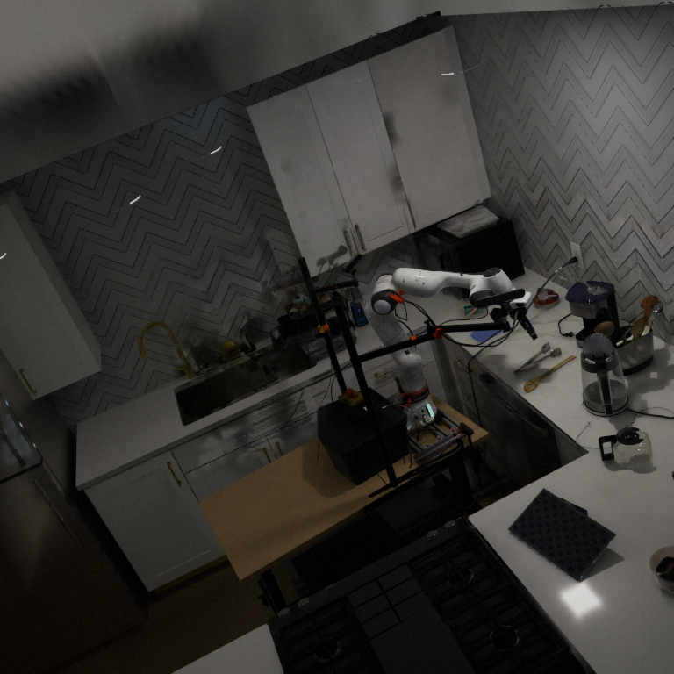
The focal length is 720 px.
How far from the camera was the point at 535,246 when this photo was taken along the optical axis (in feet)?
12.233

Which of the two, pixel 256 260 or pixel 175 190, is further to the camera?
pixel 256 260

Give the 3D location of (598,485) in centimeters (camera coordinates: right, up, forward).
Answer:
(88.7, -50.5, 244.2)

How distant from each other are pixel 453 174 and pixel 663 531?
2.221 m

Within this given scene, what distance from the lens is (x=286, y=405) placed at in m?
3.697

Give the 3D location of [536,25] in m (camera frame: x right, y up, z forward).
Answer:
(0.805, 1.254, 2.898)

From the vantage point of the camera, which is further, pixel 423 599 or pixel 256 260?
pixel 256 260

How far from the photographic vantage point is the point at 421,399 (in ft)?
10.615

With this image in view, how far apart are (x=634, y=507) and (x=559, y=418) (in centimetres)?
54.5

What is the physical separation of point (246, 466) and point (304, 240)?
1.218m

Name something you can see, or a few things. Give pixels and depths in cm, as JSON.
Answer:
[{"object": "chequered board", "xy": [576, 553], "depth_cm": 220.3}, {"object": "black stove grates", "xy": [374, 660], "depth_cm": 209.5}, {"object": "clear container", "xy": [603, 376], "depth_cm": 259.1}]

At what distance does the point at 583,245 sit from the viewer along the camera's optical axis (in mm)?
3285

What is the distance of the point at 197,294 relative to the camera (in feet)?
13.060

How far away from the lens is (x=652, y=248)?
2.811m

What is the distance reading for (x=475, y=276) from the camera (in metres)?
2.966

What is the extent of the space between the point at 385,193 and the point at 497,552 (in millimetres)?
2049

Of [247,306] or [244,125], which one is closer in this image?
[244,125]

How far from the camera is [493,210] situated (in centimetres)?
402.2
